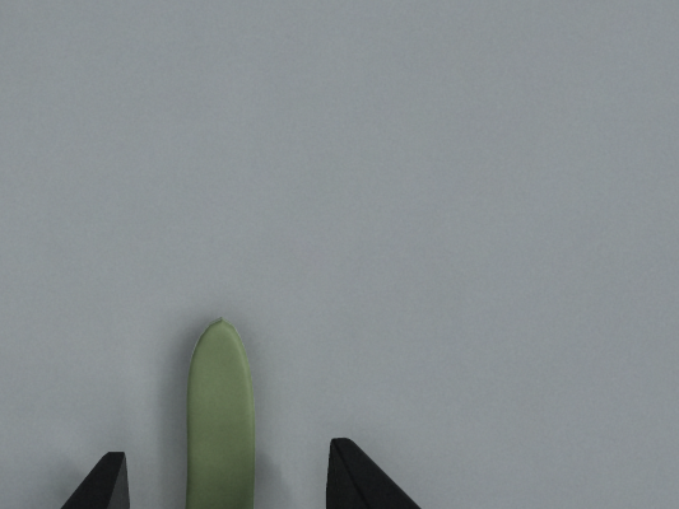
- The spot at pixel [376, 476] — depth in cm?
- roughly 9.5cm
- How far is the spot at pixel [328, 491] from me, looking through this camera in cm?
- roughly 11.2cm
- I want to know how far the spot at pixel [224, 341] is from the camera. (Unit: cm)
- roughly 11.2cm
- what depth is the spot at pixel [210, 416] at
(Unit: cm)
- roughly 11.2cm
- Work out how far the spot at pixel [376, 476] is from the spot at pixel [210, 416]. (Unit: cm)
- roughly 3.1cm
